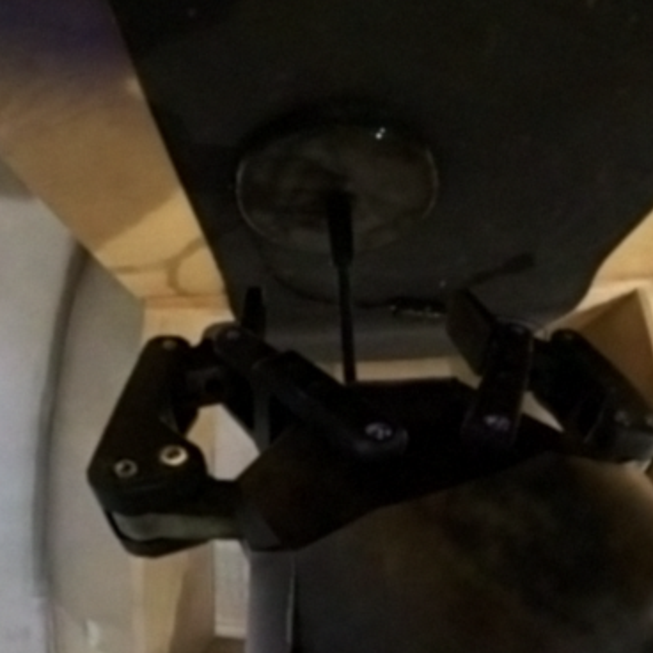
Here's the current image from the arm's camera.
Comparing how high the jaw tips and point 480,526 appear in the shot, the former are higher.
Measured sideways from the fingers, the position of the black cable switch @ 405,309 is 0.083 meters right.
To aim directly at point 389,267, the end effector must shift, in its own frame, down.
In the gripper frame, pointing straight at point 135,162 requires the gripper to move up.
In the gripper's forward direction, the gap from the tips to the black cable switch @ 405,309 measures 0.174 meters.
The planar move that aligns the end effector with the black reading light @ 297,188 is 0.024 meters left and 0.037 meters up.
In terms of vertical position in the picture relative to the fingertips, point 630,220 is further up.
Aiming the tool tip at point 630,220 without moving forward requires 0.288 meters right and 0.022 meters up.
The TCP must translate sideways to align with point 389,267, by 0.062 meters right.
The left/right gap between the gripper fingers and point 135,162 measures 0.127 meters left.
